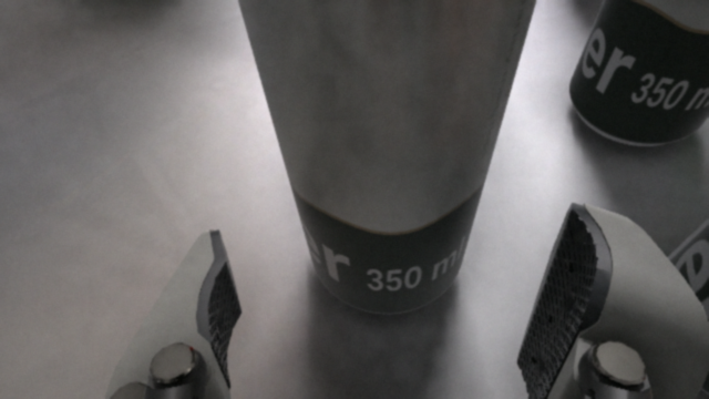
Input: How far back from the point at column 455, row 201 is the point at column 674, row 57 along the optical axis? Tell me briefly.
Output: Approximately 5.1 cm.
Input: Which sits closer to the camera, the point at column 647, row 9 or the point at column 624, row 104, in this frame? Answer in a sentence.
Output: The point at column 647, row 9 is closer.
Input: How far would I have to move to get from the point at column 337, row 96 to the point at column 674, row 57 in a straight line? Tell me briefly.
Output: Straight line: 14.4 cm.
